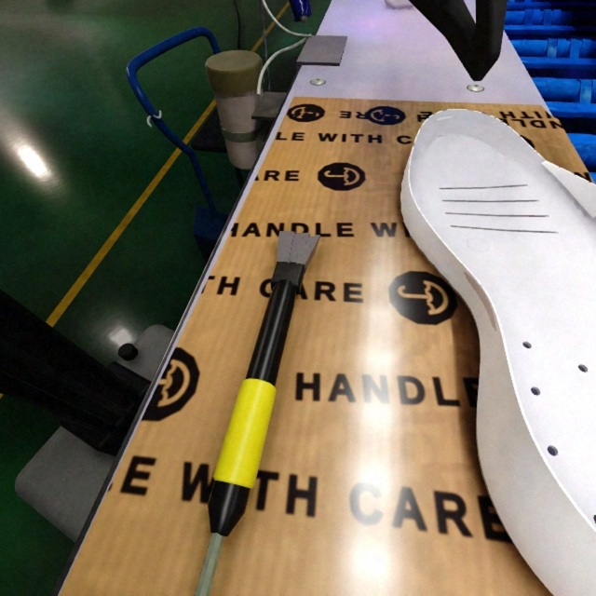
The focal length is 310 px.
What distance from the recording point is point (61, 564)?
741 millimetres

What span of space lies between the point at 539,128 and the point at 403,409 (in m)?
0.264

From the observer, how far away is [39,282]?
125.2 centimetres

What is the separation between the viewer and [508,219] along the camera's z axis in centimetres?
17.5

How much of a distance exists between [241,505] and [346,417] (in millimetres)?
49

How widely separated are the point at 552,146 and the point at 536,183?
0.077 m

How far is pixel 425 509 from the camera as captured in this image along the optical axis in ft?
0.355

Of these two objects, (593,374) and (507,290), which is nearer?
(593,374)

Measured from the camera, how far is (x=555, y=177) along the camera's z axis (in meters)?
0.184

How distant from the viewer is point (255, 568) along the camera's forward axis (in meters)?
0.101

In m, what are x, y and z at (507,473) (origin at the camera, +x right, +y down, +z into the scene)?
(0.064, 0.053, 0.095)

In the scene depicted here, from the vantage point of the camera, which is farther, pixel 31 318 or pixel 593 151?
pixel 31 318

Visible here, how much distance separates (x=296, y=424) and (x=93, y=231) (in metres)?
1.629

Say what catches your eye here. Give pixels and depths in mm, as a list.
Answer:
- brush (232, 474): 103 mm
- thin flexible tube (204, 582): 91 mm

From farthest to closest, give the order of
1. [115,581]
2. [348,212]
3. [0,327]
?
[0,327] > [348,212] > [115,581]

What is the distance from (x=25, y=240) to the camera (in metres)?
1.397

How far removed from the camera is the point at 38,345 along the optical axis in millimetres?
449

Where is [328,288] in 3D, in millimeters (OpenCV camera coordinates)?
(16, -5, 165)
